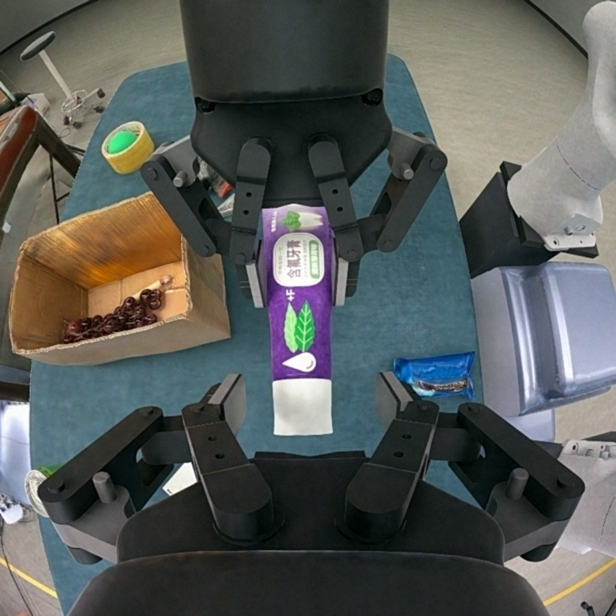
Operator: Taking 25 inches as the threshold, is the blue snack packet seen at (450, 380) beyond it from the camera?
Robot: no
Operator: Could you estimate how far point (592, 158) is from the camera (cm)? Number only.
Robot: 26.6
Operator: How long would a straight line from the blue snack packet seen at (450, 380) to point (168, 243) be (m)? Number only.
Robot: 0.387
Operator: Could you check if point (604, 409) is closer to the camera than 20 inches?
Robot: no
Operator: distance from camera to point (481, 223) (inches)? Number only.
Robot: 22.0
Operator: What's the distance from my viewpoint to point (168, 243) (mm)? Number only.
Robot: 369
